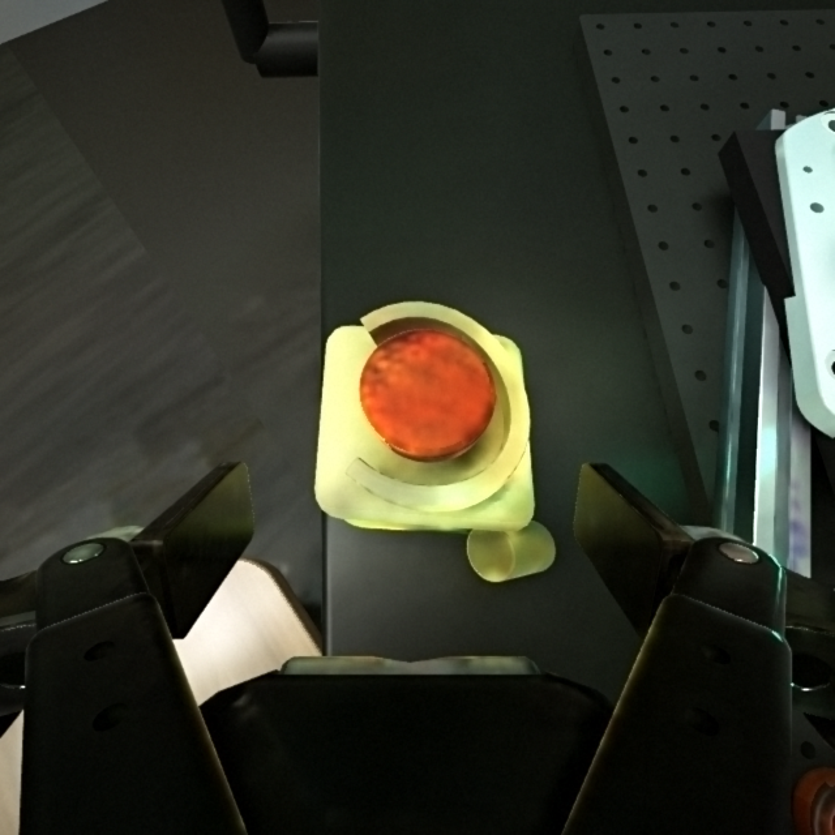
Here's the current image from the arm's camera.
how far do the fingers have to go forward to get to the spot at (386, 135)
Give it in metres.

The spot at (386, 135) is 0.199 m ahead.

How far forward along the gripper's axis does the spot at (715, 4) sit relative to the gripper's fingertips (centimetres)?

27.6 cm more.

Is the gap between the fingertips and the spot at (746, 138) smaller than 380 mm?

yes

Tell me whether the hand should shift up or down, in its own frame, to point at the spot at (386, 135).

Move the gripper up.

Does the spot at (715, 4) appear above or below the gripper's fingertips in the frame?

In the frame, the spot at (715, 4) is above the gripper's fingertips.

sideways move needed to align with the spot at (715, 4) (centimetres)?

About 22.3 cm to the right.

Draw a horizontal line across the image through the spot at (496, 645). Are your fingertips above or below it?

In the image, the fingertips are above the spot at (496, 645).

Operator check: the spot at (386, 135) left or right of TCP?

My answer: left.

